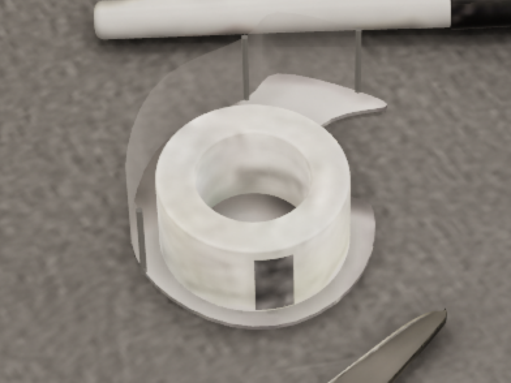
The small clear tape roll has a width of 2.1 inches.
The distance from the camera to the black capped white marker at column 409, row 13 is 25.1 inches.
